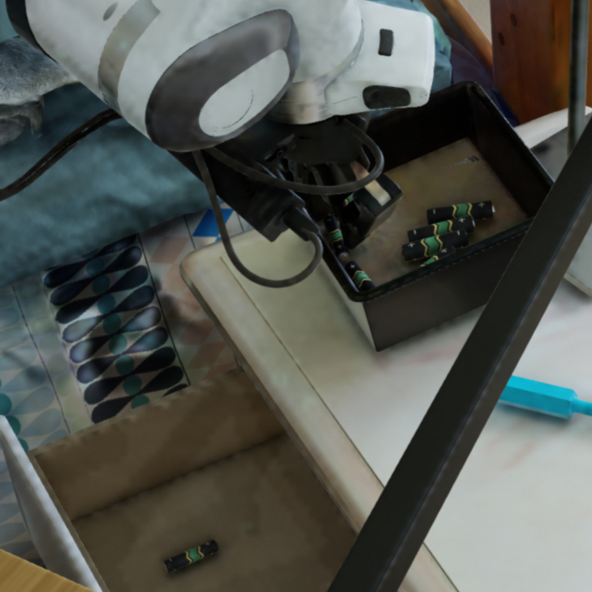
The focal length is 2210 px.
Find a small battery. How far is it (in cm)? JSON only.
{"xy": [183, 558], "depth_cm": 166.2}
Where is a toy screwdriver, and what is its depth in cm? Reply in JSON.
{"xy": [546, 404], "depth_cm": 151.7}
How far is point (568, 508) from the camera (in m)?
1.466
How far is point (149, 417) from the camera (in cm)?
168.1
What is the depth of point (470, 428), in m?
1.014
